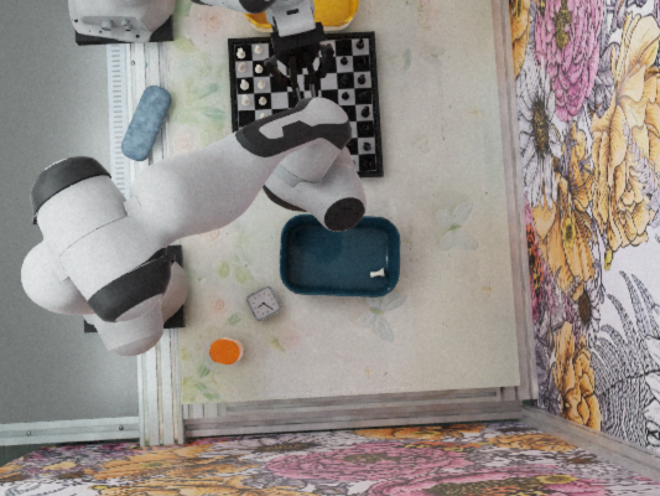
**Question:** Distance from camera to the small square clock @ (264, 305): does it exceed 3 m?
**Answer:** no

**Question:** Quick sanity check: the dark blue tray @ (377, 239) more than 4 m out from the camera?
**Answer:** no

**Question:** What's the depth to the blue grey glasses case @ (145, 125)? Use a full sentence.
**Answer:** The picture puts the blue grey glasses case @ (145, 125) at a depth of 1.68 m.

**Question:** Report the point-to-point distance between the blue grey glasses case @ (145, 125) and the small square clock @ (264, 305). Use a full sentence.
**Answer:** The distance from the blue grey glasses case @ (145, 125) to the small square clock @ (264, 305) is 0.45 m.

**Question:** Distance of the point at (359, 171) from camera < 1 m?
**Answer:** no

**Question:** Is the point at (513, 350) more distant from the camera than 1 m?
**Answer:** yes

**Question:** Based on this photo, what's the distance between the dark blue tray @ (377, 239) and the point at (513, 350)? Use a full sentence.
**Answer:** The distance from the dark blue tray @ (377, 239) to the point at (513, 350) is 0.36 m.

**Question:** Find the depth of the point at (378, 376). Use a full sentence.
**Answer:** From the look of it, the point at (378, 376) is 1.70 m from the camera.

